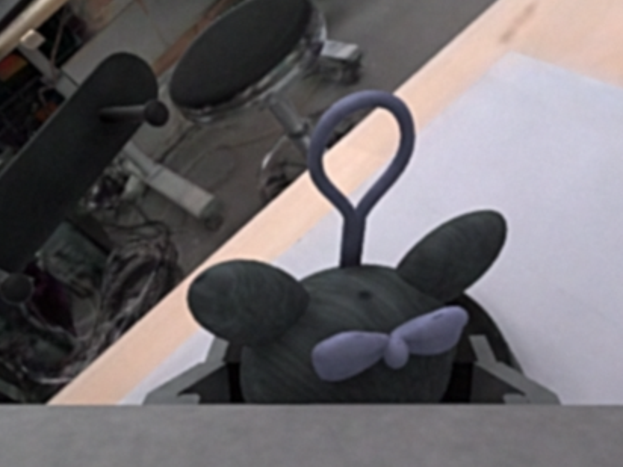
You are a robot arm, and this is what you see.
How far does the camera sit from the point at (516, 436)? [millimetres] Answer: 125 millimetres
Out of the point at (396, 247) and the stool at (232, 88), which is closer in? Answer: the point at (396, 247)
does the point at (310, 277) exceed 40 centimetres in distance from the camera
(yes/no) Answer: no
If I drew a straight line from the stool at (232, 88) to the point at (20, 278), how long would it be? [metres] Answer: 0.915 metres
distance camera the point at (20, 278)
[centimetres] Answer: 17.2 centimetres
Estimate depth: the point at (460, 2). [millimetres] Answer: 1720 millimetres
